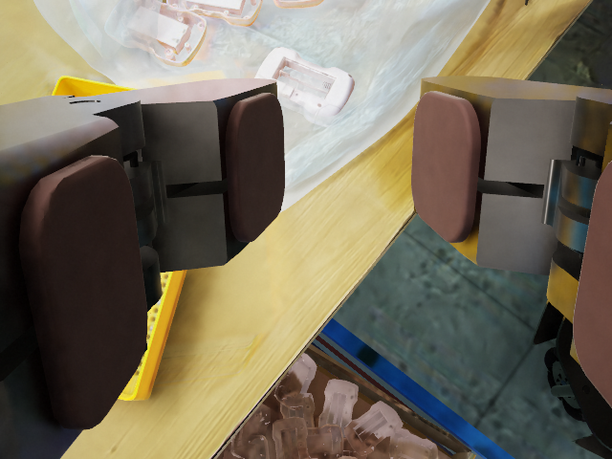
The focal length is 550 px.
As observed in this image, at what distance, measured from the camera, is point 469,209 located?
108 millimetres

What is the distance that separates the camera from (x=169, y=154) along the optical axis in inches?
4.04

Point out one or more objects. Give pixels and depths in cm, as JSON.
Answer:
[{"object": "plastic housing", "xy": [335, 95], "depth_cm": 49.2}, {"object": "pink housing", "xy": [177, 32], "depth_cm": 51.5}]

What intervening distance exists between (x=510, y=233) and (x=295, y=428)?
2.637 feet

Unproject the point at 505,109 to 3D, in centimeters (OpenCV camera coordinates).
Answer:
(3.6, -2.1, 9.9)

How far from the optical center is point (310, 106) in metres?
0.490

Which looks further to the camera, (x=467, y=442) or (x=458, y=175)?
(x=467, y=442)

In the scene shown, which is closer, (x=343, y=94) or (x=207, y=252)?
(x=207, y=252)

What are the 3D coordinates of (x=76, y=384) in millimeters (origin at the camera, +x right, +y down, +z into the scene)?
(-24, 17, 59)

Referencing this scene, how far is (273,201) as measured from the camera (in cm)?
13.1

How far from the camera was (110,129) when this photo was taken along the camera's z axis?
0.071 metres

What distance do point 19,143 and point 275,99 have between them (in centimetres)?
7.5

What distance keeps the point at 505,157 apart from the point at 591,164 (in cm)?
1.4

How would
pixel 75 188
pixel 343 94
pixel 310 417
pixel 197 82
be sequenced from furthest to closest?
pixel 310 417 → pixel 343 94 → pixel 197 82 → pixel 75 188

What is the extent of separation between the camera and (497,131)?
0.101 m

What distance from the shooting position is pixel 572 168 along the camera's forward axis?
9.2 cm

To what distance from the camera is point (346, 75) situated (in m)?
0.498

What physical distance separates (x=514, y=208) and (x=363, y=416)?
834 mm
